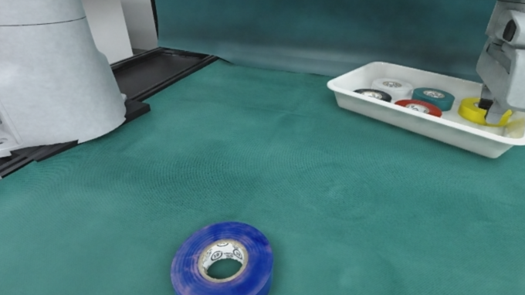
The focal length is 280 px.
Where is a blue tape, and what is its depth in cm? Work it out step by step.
Pixel: (214, 293)
Opposite edges: (170, 271), (272, 271)
Apparent span = 272 - 170 = 102 px
Physical span ≈ 7.4 cm
Depth = focal length × physical span / apparent span = 280 × 7.4 / 102 = 20.3 cm
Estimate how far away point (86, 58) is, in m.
0.353
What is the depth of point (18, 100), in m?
0.320
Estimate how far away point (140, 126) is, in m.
0.424
